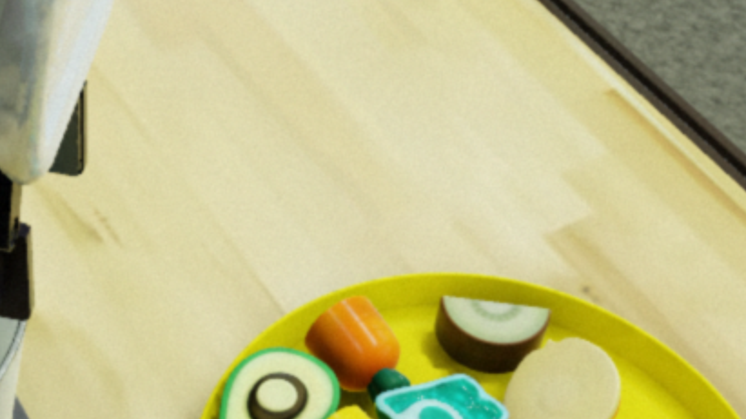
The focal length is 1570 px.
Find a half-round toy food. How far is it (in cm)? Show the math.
Position in the image: (467, 341)
Endpoints: (434, 330), (542, 344)
Span in the image = √((542 − 434)² + (344 − 330)²) = 109 px
True span ≈ 4.9 cm
Depth = focal length × true span ÷ span in the image = 1570 × 4.9 ÷ 109 = 70.6 cm
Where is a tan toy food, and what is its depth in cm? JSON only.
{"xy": [559, 392], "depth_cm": 68.5}
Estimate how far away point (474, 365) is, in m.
0.721
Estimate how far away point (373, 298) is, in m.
0.736
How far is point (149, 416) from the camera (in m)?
0.709
